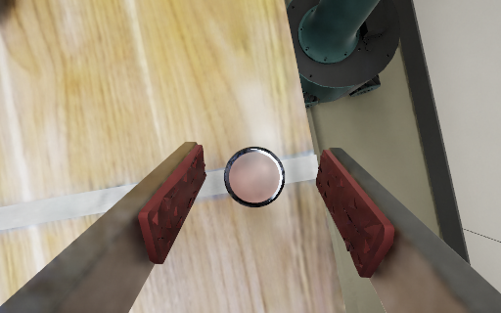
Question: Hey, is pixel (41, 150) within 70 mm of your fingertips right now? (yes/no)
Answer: no

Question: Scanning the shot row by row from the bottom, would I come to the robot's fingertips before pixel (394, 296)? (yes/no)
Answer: no

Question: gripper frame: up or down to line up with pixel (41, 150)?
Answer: down

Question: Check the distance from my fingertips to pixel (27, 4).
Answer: approx. 219 mm

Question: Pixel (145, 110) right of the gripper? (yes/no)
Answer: no

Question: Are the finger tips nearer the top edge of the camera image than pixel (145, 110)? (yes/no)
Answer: no

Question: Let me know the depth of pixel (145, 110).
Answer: approx. 134 mm

